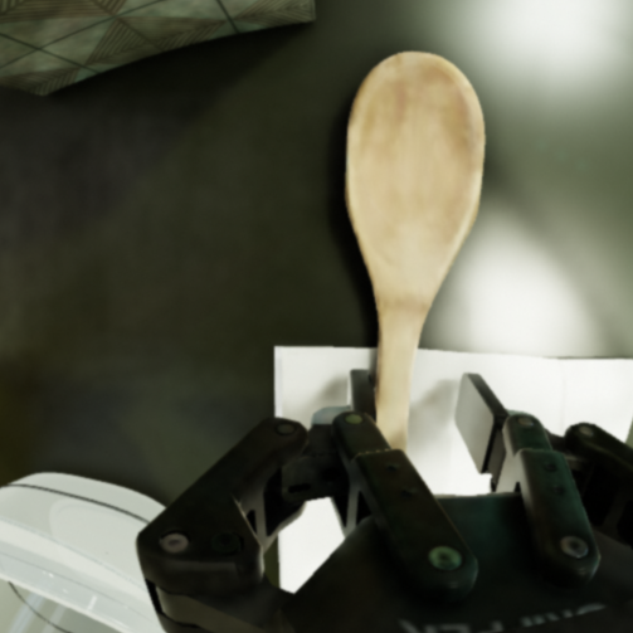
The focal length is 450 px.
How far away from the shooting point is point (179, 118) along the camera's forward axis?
152mm

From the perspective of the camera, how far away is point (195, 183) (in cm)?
15.9

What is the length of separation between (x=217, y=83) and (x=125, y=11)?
0.163 ft

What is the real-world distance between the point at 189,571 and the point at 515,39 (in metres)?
0.192

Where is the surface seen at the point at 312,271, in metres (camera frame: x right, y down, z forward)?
(-0.001, -0.017, 0.166)

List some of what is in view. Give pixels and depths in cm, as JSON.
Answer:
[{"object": "wooden spoon", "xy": [394, 223], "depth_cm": 14.9}, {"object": "empty clear plastic bowl", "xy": [16, 590], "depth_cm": 19.0}]

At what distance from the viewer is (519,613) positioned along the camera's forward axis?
0.059 m

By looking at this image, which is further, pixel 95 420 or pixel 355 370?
pixel 95 420

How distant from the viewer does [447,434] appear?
18.0 cm

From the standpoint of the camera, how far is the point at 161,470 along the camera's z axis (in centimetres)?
19.2

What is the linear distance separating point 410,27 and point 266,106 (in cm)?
6.0

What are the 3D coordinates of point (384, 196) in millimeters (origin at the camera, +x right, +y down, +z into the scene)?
(22, -40, 148)

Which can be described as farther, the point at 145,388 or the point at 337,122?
the point at 145,388

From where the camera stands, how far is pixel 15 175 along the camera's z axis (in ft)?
0.516

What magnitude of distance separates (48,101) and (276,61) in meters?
0.093

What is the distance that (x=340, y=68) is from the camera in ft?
0.480

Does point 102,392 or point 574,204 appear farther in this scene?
point 102,392

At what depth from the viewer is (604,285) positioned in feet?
0.535
